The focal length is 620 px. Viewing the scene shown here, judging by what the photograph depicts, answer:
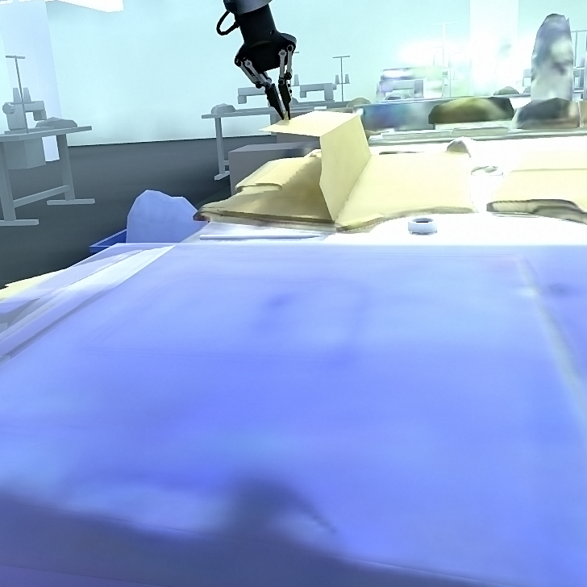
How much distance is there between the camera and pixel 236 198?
0.893 meters

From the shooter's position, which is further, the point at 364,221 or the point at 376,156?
the point at 376,156

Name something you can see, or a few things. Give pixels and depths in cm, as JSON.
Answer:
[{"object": "large tan sheet", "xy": [319, 200], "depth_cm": 81.4}]

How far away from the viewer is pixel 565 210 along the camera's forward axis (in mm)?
681

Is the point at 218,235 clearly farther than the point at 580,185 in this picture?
No

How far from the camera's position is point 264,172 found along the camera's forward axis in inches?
45.82

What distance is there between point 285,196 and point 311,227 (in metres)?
0.171

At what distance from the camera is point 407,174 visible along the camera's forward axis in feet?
3.354

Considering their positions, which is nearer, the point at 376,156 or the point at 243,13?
the point at 243,13

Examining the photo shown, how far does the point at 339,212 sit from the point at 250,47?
0.305 metres

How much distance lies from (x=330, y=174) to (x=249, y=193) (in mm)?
215

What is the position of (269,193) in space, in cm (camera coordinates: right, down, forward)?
(-3.6, -14.9, 91.7)

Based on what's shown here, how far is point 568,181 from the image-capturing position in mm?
822

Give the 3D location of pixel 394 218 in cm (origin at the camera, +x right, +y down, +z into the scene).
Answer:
(11.9, -9.0, 73.9)

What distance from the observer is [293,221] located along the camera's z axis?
0.717 metres

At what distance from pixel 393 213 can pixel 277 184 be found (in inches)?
11.50

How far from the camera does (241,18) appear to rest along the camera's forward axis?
0.834m

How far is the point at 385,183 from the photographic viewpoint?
0.946 meters
